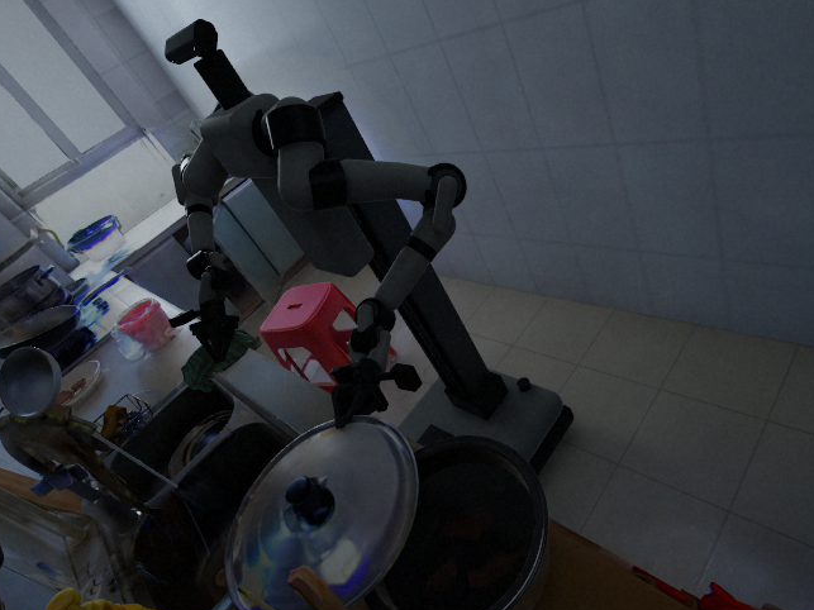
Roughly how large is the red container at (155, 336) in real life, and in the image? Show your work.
True size ~ 18.0 cm
Opposite edges: (123, 311), (161, 349)
Size in the image = sqrt((161 - 123)**2 + (349 - 311)**2) = 54 px
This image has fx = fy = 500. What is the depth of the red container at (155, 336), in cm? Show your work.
Distance = focal length * true size / size in the image = 500 * 18.0 / 54 = 166.7 cm
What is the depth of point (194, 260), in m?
1.210
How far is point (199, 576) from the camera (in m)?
1.100
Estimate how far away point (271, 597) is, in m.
0.615
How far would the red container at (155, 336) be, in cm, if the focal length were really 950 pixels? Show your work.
Distance = focal length * true size / size in the image = 950 * 18.0 / 54 = 316.7 cm
